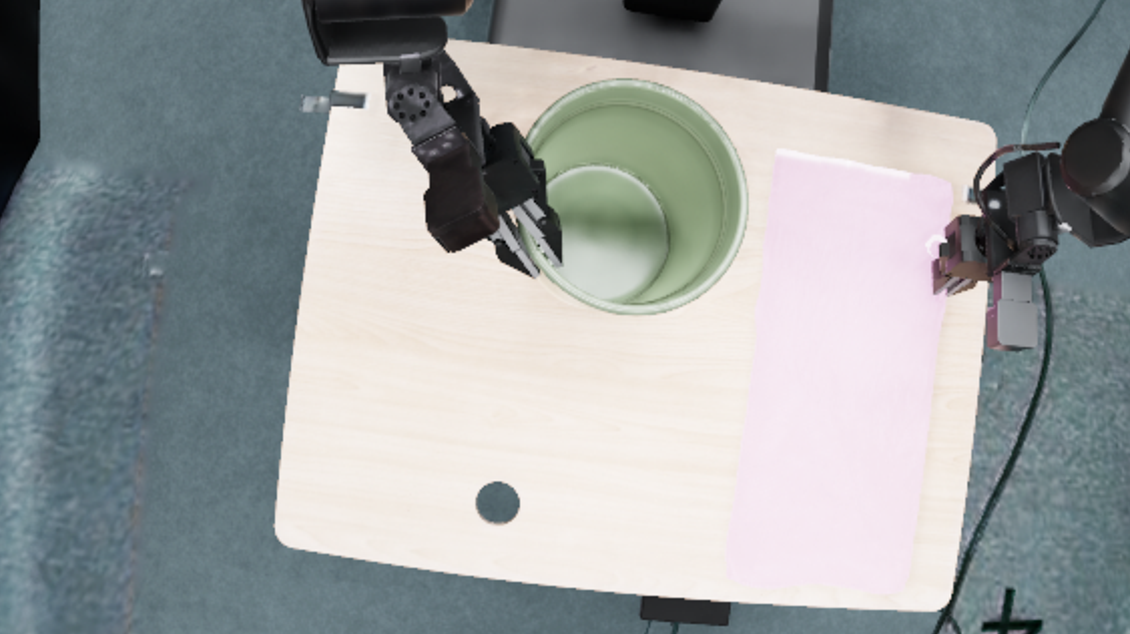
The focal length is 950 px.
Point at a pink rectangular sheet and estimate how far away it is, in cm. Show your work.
Position in the image: (862, 488)
Opposite edges: (816, 583), (867, 164)
Apparent size = √((867 - 816)² + (583 - 164)²) = 422 px
Actual size ≈ 49.2 cm
Distance = focal length · actual size / apparent size = 950 · 49.2 / 422 = 110.8 cm
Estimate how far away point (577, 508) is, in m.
1.028
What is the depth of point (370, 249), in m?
1.033
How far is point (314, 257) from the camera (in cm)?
102.7
